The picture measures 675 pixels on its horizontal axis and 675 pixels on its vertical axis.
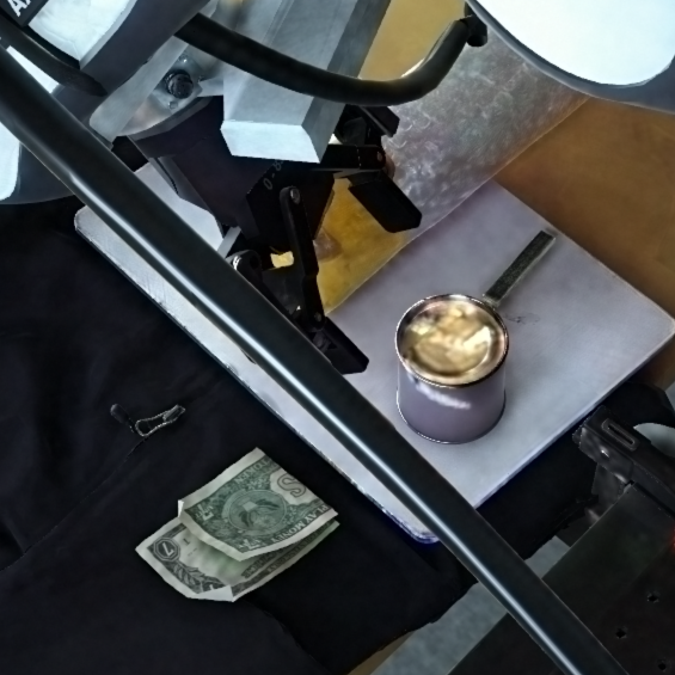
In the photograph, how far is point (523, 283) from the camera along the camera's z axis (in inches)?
41.46

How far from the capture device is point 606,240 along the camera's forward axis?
1.09m

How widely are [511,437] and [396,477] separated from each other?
0.59 m

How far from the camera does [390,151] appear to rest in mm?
1034

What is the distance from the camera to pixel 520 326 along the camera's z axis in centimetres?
103.6

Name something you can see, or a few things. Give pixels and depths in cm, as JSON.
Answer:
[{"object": "green dollar bill", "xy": [264, 526], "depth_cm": 96.8}, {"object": "small tin", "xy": [436, 390], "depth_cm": 95.6}, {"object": "dark bar", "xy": [513, 272], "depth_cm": 105.2}]

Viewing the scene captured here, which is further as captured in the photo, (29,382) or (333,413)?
(29,382)

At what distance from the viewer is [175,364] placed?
3.421 feet

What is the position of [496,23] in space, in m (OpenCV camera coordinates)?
(0.031, -0.060, 0.360)

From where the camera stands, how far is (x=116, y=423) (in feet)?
3.33

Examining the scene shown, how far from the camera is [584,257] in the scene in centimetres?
106.3

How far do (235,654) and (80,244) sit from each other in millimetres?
278

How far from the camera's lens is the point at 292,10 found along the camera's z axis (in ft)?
2.58

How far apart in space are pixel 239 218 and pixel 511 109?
0.881 ft

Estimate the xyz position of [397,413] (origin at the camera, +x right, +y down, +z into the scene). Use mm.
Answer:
(32, 41, 1005)

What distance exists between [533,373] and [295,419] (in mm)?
132

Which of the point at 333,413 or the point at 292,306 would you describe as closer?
the point at 333,413

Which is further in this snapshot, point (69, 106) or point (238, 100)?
point (238, 100)
